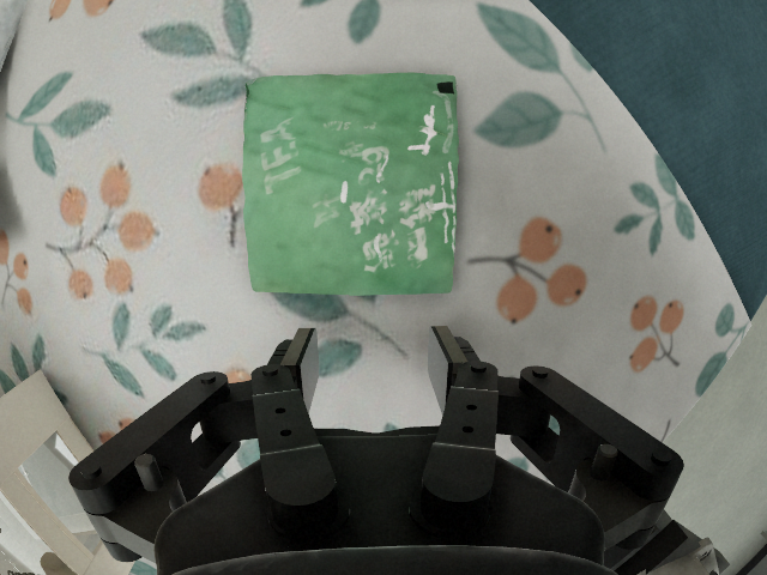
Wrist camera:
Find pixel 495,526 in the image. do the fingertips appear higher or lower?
Higher
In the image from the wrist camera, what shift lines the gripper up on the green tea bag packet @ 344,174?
Left 0.4 inches, up 2.8 inches
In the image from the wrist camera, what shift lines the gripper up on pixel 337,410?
Left 0.7 inches, down 1.8 inches
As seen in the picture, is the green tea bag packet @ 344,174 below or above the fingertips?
Above
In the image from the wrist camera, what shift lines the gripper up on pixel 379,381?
Right 0.1 inches, down 1.1 inches
